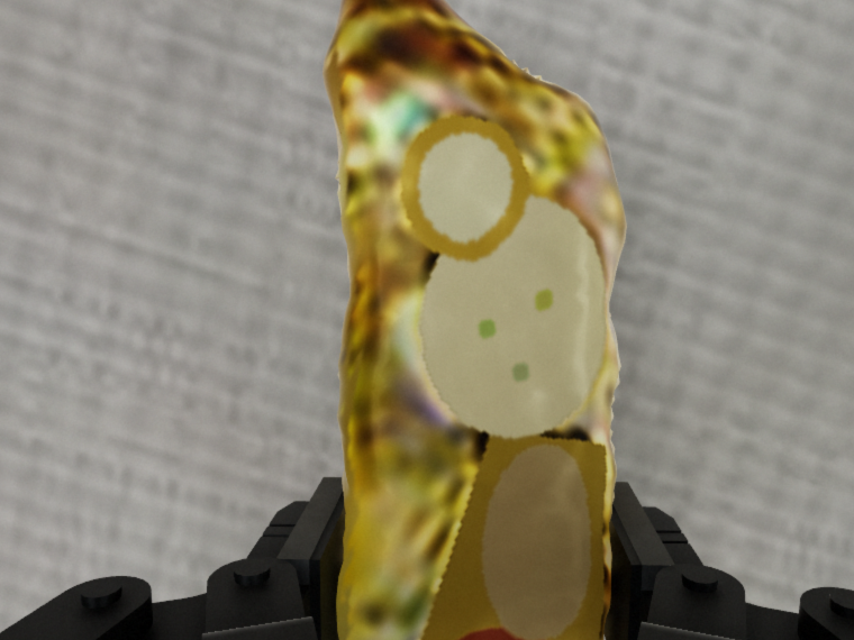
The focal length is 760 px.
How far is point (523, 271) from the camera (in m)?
0.116
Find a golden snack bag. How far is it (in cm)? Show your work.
Pixel: (516, 193)
Endpoints: (342, 325), (611, 318)
Span in the image = √((611 − 342)² + (325 − 318)²) = 269 px
Physical span ≈ 4.2 cm
Depth = focal length × physical span ÷ span in the image = 760 × 4.2 ÷ 269 = 11.9 cm
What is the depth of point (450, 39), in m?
0.113
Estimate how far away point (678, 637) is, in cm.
8.4
